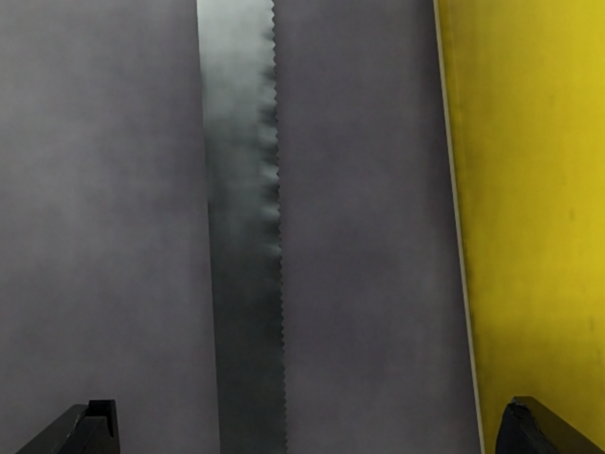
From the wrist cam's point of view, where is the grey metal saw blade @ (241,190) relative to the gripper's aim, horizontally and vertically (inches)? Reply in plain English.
0.4 inches left and 0.7 inches up to line up with the grey metal saw blade @ (241,190).
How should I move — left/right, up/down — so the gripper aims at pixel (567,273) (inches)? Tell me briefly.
Slide 1.6 inches right and 0.3 inches up.
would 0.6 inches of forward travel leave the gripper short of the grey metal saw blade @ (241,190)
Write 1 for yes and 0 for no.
1
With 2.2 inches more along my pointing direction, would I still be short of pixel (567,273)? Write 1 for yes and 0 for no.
0
